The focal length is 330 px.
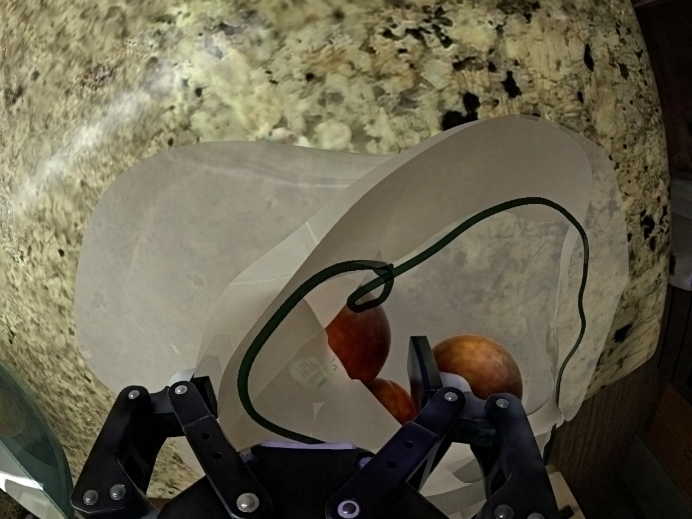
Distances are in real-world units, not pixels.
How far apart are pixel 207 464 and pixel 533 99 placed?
22.2 centimetres

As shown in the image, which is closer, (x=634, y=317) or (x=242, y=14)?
(x=242, y=14)

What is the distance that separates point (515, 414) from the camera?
94mm

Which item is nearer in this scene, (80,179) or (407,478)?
(407,478)

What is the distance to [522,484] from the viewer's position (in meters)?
0.069

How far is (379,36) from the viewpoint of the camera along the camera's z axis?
141 mm

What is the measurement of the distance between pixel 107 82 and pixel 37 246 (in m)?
0.140

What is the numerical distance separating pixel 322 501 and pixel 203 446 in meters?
0.038

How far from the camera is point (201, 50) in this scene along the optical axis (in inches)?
5.54

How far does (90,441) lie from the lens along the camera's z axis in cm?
25.5

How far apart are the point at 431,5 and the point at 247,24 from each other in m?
0.098

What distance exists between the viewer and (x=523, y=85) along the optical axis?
0.148 metres

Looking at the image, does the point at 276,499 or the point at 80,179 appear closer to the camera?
the point at 276,499

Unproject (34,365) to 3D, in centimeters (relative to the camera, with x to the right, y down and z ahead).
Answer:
(-32.3, 11.0, 21.8)

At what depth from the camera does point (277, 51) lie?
14.3 centimetres

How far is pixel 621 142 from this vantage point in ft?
0.512

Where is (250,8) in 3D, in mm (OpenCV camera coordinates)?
(-51, -133, 134)
